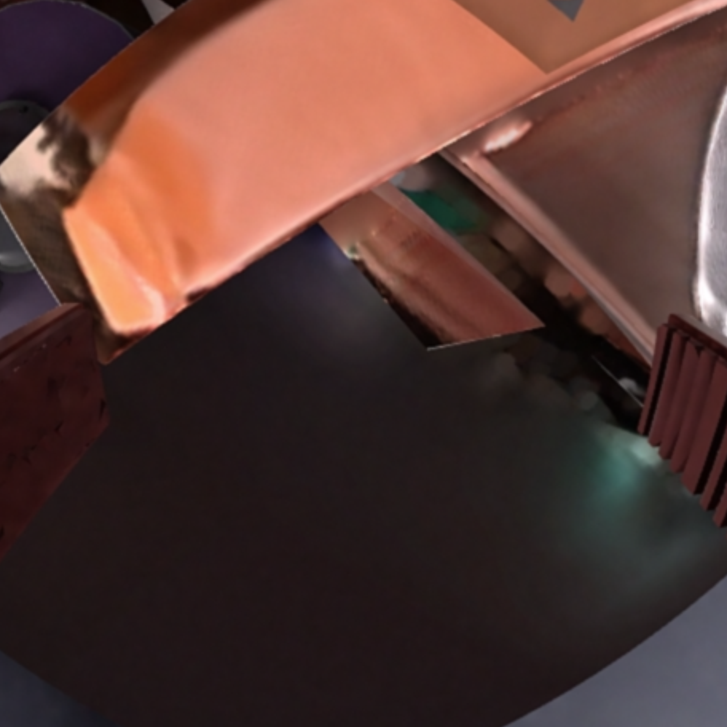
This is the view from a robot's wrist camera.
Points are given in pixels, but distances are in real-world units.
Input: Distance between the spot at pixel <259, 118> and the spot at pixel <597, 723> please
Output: 1.947 meters
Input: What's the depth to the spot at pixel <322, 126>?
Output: 0.112 meters
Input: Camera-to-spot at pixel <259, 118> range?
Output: 0.112 meters
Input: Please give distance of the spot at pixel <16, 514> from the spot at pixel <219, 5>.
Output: 0.117 meters
